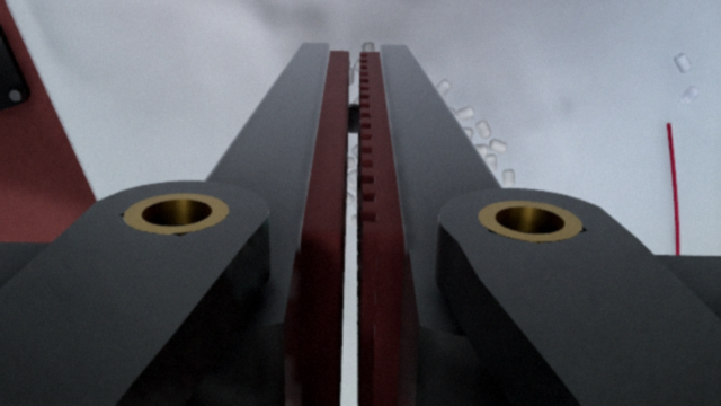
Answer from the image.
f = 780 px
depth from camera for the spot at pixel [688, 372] 0.032 meters
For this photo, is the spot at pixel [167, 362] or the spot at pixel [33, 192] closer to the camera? the spot at pixel [167, 362]
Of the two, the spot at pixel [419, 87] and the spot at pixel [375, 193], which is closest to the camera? the spot at pixel [375, 193]
